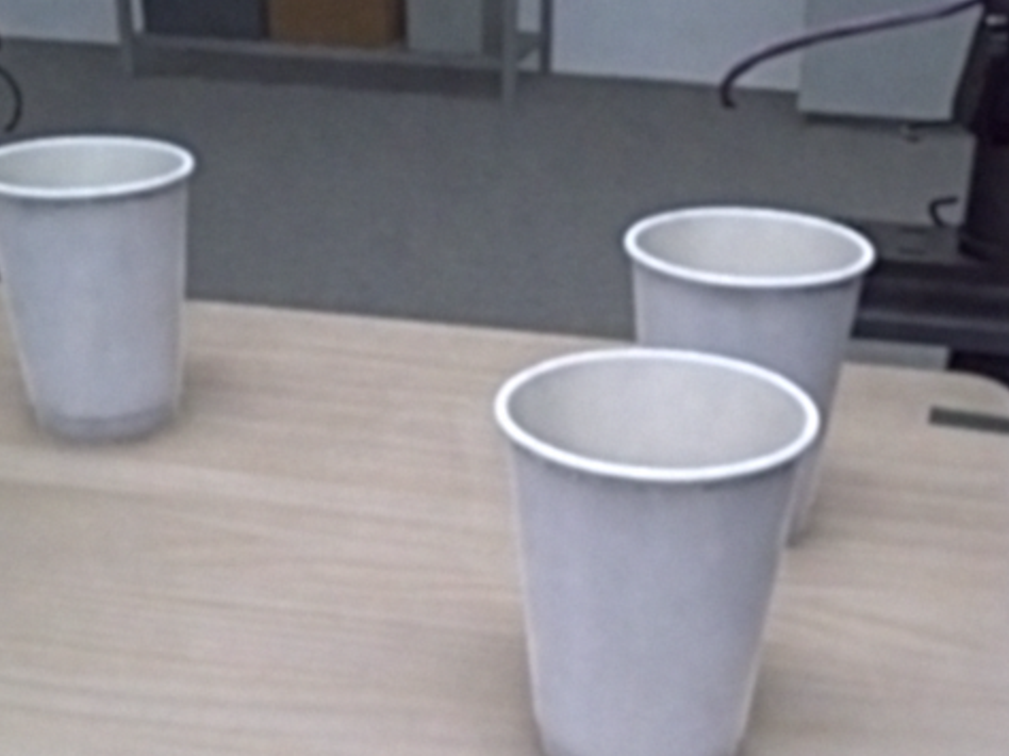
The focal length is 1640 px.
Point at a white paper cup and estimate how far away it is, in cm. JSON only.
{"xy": [43, 199], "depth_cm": 62.9}
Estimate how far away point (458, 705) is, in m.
0.517
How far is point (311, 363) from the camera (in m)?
0.780
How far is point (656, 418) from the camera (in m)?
0.495
